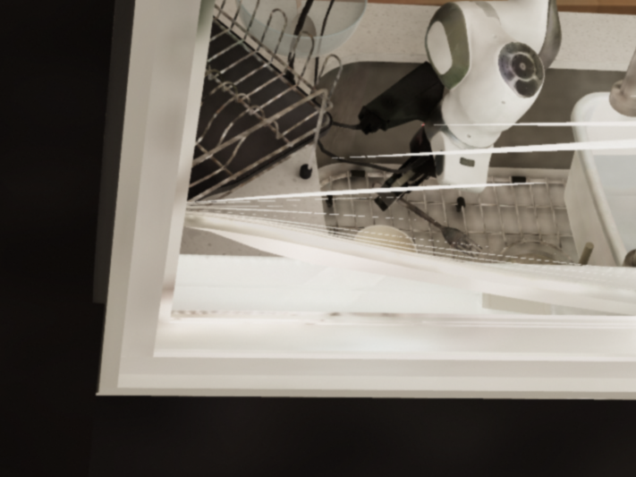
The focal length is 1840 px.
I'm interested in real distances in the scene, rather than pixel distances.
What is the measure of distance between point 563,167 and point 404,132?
0.26m

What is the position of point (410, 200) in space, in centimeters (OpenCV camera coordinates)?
(13.3, -5.6, 266.1)

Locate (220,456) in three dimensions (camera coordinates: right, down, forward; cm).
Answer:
(-10.5, 23.5, 198.0)

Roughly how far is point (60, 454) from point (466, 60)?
0.73 m

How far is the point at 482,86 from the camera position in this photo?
227.4cm

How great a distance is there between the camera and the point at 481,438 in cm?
200.1

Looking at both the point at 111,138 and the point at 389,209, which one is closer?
the point at 111,138

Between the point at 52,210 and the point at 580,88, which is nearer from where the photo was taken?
the point at 52,210

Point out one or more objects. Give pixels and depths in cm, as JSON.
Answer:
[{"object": "sink grid", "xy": [462, 202], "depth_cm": 264.1}, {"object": "dish drying rack", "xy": [234, 123], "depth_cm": 229.4}, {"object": "tap spout", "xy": [635, 72], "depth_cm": 221.6}]

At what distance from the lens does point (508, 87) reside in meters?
2.25

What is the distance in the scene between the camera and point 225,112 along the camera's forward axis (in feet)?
7.56

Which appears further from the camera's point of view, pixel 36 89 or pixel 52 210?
pixel 52 210

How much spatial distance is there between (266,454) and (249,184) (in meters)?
0.45

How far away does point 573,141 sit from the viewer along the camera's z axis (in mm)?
2678

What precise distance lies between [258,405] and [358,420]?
0.371ft

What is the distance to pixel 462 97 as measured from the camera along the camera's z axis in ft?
7.57

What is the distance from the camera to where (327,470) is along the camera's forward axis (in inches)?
79.55

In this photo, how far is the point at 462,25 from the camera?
2305mm
